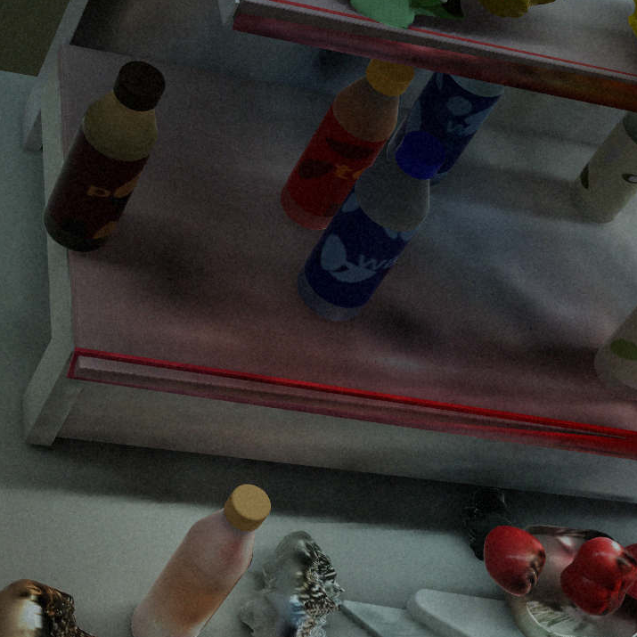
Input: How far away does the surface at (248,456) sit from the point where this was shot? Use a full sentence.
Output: The surface at (248,456) is at a depth of 1.87 meters.
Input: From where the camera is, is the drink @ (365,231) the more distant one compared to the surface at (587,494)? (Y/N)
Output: N
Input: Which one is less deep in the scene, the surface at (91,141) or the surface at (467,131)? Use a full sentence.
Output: Depth-wise, of the surface at (91,141) and the surface at (467,131), the nearer is the surface at (91,141).
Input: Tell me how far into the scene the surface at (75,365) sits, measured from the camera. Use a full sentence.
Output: The surface at (75,365) lies at roughly 1.68 meters from the camera.
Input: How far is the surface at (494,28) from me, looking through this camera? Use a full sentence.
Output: The distance between the camera and the surface at (494,28) comes out to 1.53 meters.
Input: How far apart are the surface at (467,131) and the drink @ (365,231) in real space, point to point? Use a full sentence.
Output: The surface at (467,131) and the drink @ (365,231) are 0.24 meters apart.
